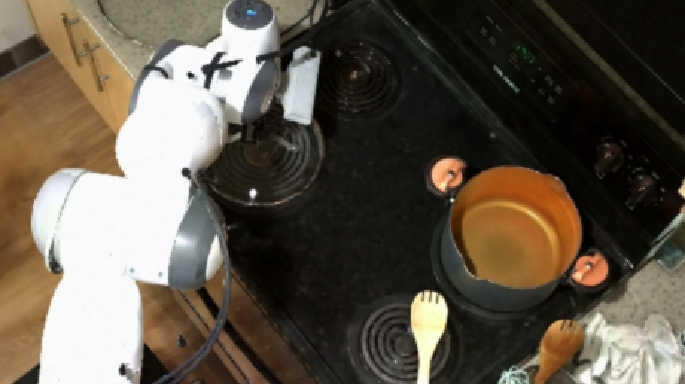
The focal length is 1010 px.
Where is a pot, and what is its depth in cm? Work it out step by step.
Location: (504, 215)
Edges: (502, 167), (536, 305)
Apparent size = √((536 - 502)² + (305 - 167)²) = 142 px
True size ≈ 24.3 cm
Depth = focal length × true size / apparent size = 1010 × 24.3 / 142 = 172.8 cm
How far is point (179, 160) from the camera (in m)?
1.136
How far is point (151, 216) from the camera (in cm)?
109.4
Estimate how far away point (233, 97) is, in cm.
143.4
